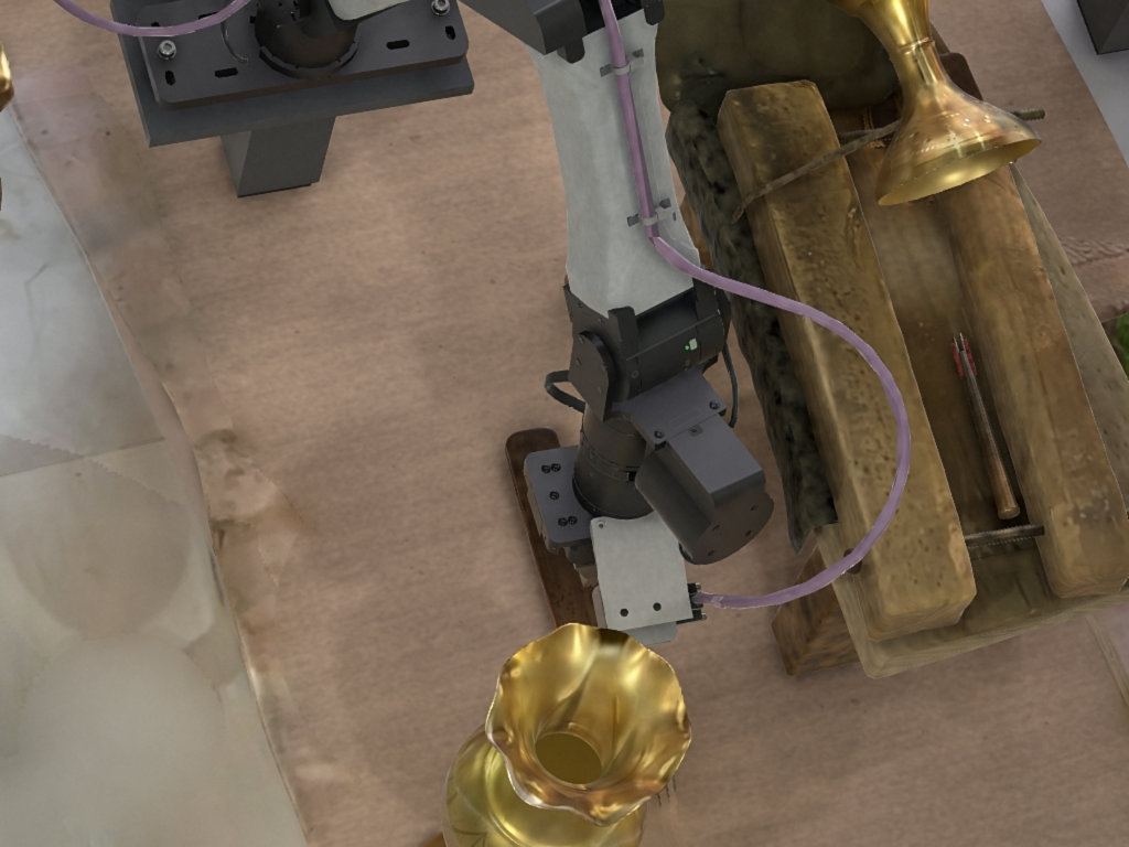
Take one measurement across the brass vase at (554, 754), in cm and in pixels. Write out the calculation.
Actual size ≈ 9.7 cm
Edges: (486, 721), (647, 800)
Size in pixels = √((647 - 486)² + (800 - 721)²) = 179 px
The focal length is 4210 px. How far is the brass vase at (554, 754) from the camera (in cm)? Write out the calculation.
Distance = focal length × actual size / size in pixels = 4210 × 9.7 / 179 = 228.1 cm
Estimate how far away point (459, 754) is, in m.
2.404
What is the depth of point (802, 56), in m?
2.577
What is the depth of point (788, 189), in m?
2.533
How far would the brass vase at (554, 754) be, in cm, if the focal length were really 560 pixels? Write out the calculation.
Distance = focal length × actual size / size in pixels = 560 × 9.7 / 179 = 30.3 cm
